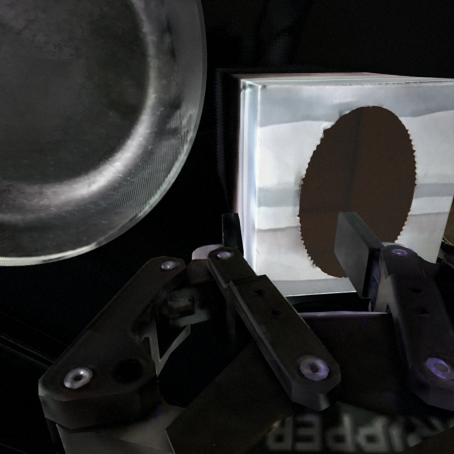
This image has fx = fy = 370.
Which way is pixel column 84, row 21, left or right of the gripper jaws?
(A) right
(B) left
(B) left
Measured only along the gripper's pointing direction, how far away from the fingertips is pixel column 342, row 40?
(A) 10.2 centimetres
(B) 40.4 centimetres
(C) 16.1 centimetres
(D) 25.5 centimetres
(C) 16.1 centimetres
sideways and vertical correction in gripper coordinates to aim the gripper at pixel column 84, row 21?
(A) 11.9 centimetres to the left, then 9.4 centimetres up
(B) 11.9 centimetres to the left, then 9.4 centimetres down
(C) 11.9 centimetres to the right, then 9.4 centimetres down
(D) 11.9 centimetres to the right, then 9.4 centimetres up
(A) 11.9 centimetres to the left, then 9.4 centimetres up
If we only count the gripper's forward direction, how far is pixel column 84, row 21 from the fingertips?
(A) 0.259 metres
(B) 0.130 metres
(B) 0.130 metres
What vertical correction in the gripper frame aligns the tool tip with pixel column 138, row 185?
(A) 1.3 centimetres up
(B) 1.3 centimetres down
(B) 1.3 centimetres down
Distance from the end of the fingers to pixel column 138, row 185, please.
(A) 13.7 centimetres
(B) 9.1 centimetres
(A) 13.7 centimetres
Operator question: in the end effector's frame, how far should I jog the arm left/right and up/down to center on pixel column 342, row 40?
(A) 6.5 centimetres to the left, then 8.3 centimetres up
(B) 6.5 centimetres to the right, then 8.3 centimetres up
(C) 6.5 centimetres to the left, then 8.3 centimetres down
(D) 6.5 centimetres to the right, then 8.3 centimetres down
(B) 6.5 centimetres to the right, then 8.3 centimetres up
